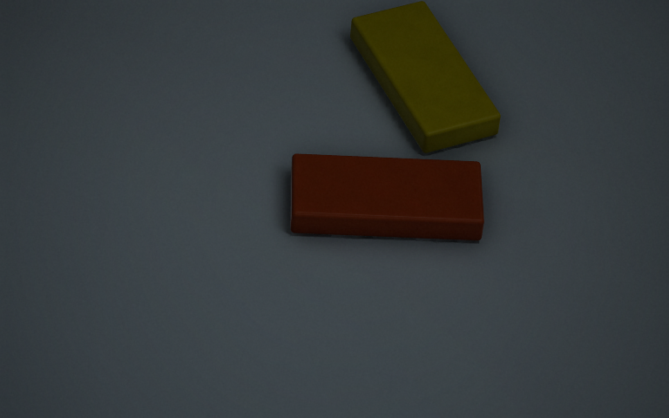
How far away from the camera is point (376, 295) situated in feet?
1.913

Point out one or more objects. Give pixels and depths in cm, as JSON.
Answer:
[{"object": "yellow domino", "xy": [417, 48], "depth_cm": 62.9}]

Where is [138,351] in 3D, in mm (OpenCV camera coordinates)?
(-42, 30, 567)

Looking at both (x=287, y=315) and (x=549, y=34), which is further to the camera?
(x=549, y=34)

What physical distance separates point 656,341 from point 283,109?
10.6 centimetres

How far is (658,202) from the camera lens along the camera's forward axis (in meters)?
0.609

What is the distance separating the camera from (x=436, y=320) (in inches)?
22.80

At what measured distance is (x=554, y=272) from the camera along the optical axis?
23.29 inches

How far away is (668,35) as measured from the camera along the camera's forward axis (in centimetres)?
65.0

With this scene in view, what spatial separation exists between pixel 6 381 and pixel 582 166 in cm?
14.6

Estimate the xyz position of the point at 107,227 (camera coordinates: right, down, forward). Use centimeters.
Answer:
(-5.1, 0.4, 59.2)

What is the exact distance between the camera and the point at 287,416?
0.558 metres

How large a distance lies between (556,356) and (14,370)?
0.381 ft

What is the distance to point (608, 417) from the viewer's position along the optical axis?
0.563 m

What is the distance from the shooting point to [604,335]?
0.579 meters

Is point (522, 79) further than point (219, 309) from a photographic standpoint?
Yes

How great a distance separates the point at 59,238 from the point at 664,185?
140mm

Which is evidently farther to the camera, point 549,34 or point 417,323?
point 549,34
